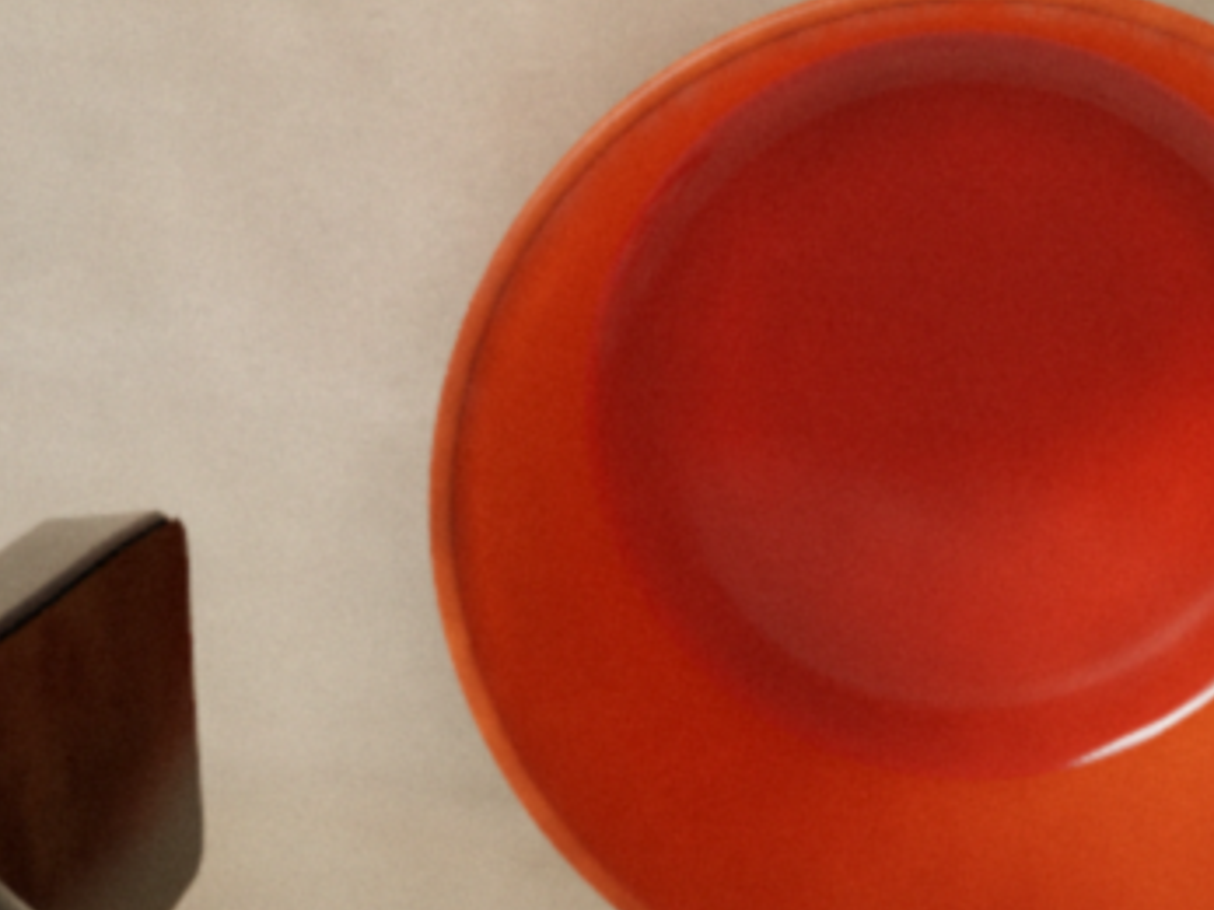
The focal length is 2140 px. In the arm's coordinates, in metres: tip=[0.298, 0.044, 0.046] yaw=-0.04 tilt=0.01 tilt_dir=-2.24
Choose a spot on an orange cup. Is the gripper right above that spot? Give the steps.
Orange cup: at (1005, 411)
Going straight down, the gripper lands at: (942, 435)
Offset right in the picture ~ 0.005 m
Offset up in the picture ~ 0.002 m
Picture right, in the arm's axes = (cos(yaw), sin(yaw)) = (cos(-0.04), sin(-0.04)) = (0.999, -0.040)
Picture up, in the arm's axes = (-sin(yaw), cos(yaw)) = (0.040, 0.999)
Move = offset right * picture right + offset up * picture up = 0.005 * (0.999, -0.040) + 0.002 * (0.040, 0.999) = (0.005, 0.002) m
Goal = tip + move = (0.298, 0.044) + (0.005, 0.002) = (0.303, 0.046) m
Length of the move = sqrt(0.005**2 + 0.002**2) = 0.005 m
Lined up (within 0.02 m)? 0.005 < 0.02, so yes
